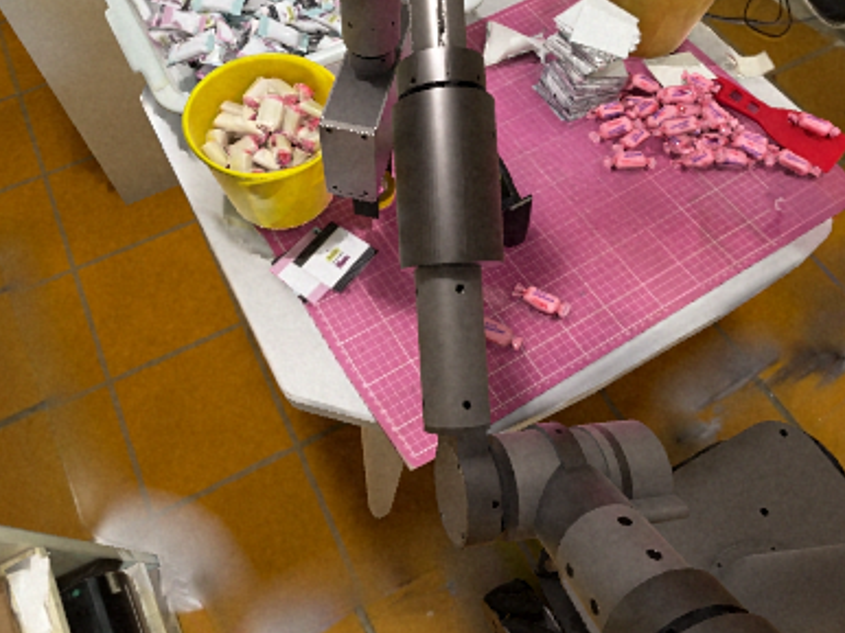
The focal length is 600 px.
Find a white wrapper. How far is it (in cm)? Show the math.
Position in the image: (594, 33)
Edges: (576, 22), (632, 44)
Size in the image = sqrt((632 - 576)**2 + (44 - 22)**2) = 60 px
True size ~ 6.8 cm
Depth = focal length * true size / size in the image = 600 * 6.8 / 60 = 68.0 cm
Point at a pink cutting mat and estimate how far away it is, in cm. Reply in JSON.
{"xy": [699, 224], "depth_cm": 65.8}
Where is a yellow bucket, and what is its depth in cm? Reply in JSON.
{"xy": [303, 202], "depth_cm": 61.4}
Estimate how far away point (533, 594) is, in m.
1.002
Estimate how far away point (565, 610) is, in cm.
99.3
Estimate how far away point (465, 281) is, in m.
0.324
